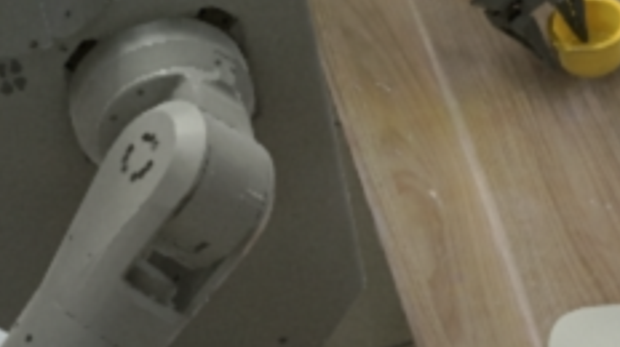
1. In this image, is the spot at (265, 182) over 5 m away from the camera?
no
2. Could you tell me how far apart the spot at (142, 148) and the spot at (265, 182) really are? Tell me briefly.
About 0.11 m, straight-line.
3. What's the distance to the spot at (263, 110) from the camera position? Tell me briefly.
Approximately 3.75 m.
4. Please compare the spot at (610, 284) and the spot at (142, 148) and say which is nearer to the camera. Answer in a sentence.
The spot at (142, 148) is closest.
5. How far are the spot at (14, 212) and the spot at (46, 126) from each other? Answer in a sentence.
It's about 0.10 m.
